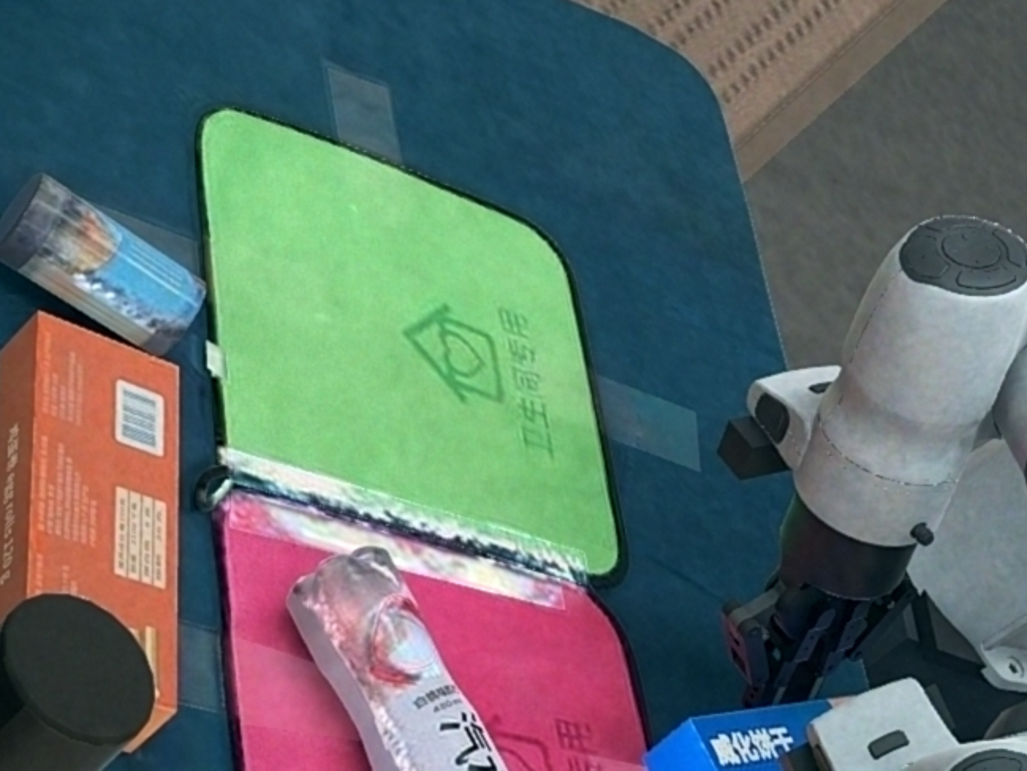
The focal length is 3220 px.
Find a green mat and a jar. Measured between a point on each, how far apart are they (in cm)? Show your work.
Green mat: at (469, 382), depth ≈ 200.1 cm
Jar: at (92, 274), depth ≈ 177.6 cm
Gap across the image ≈ 20.3 cm
Depth gap = 200.1 - 177.6 = 22.5 cm
Straight-line distance = √(gap across the image² + depth gap²) = √(20.3² + 22.5²) = 30.3 cm
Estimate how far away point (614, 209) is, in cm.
222.4
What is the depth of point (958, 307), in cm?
169.4
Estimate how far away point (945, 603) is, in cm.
217.5
